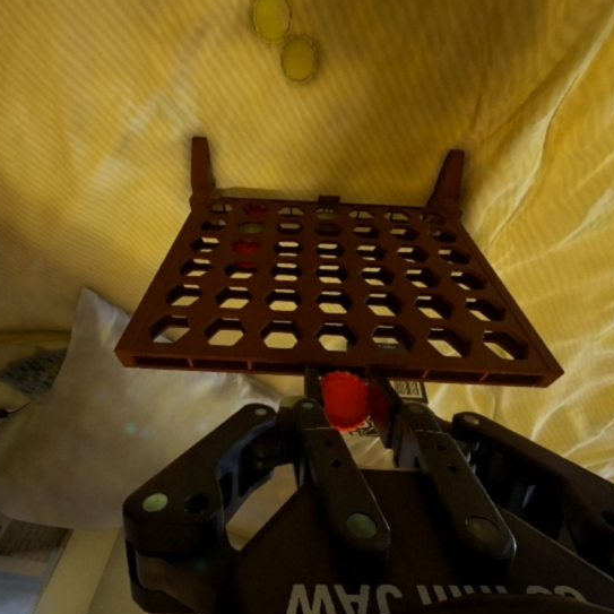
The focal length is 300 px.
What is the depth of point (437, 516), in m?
0.07
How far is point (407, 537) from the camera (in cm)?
6.8
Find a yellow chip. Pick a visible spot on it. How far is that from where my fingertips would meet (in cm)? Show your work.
Where the fingertips would meet: pixel (341, 389), depth ≈ 16.6 cm
Yellow chip: pixel (292, 53), depth ≈ 25.9 cm
Ahead = object depth - fingertip depth = 25.9 - 16.6 = 9.3 cm
Right of the fingertips ≈ -2.7 cm
Down from the fingertips ≈ -26.7 cm
Total distance = √(ahead² + right² + down²) = √(9.3² + (-2.7)² + (-26.7)²) = 28.4 cm
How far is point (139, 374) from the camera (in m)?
0.47
